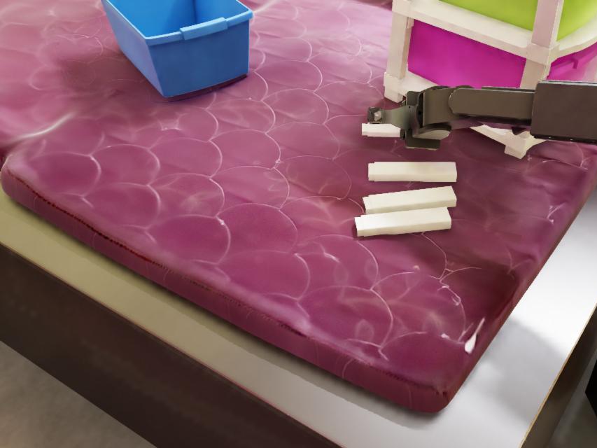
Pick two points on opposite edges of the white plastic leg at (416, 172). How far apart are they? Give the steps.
Actual size ~ 16.1 cm
Opposite edges: (369, 172), (457, 172)
Apparent size = 457 - 369 = 88 px
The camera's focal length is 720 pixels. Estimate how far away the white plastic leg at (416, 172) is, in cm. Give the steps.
Depth = focal length * actual size / apparent size = 720 * 16.1 / 88 = 131.7 cm
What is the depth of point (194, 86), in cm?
150.8
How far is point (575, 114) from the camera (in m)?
1.02
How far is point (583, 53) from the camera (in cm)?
130.5
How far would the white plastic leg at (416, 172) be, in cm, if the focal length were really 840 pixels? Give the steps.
Depth = focal length * actual size / apparent size = 840 * 16.1 / 88 = 153.7 cm
